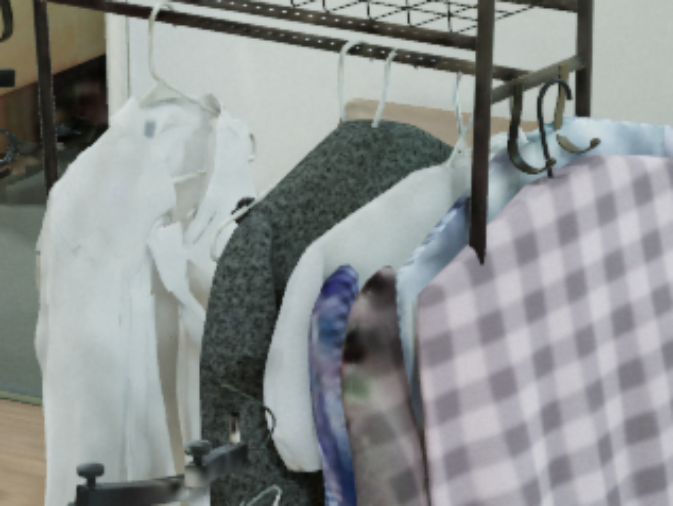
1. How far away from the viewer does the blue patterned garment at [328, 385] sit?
9.6 ft
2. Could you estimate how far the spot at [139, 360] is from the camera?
10.9 ft
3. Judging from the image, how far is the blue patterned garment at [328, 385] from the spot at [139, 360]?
1.5 ft
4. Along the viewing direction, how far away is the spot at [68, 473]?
10.5 ft
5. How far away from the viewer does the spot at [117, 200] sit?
10.6 ft
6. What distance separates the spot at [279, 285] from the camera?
10.0 ft
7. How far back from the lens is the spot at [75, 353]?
10.4 ft
